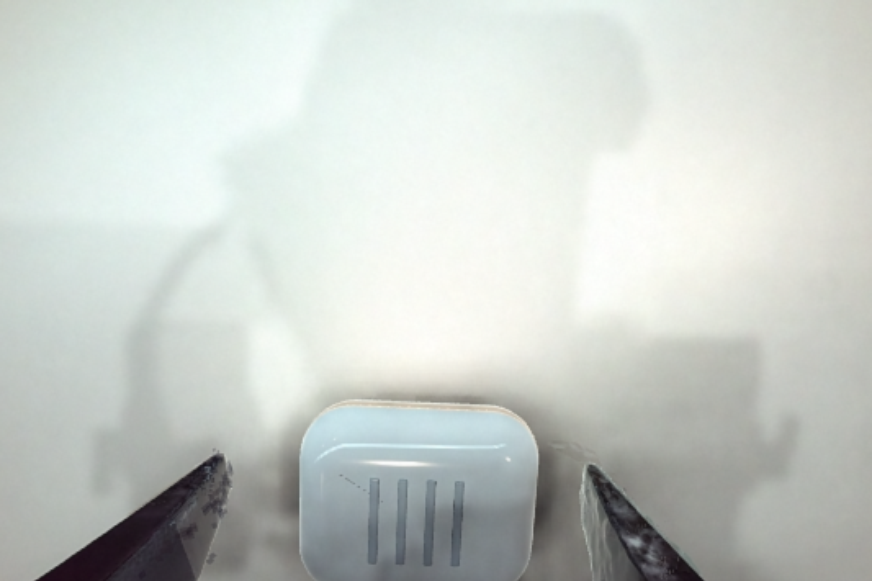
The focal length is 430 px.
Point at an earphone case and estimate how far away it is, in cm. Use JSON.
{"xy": [386, 529], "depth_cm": 9.3}
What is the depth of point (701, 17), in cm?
10.3
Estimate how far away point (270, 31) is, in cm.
10.1
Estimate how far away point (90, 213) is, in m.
0.105
